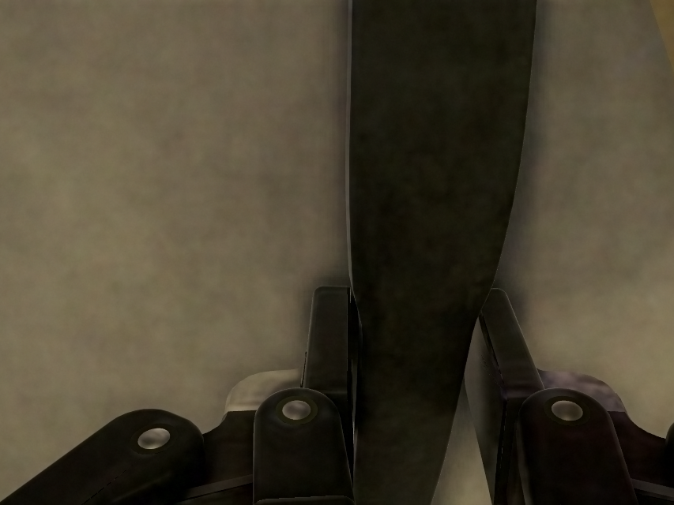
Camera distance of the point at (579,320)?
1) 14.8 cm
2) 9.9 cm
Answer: 1
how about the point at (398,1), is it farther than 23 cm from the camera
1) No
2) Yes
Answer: 1
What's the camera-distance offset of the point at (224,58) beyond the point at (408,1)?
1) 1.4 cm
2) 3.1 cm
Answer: 2
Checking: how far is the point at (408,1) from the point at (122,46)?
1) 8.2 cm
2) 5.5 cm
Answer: 2
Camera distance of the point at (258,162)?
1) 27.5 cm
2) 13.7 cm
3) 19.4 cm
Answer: 2
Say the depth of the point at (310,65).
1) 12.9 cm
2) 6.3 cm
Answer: 1
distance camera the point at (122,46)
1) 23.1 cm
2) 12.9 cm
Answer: 2
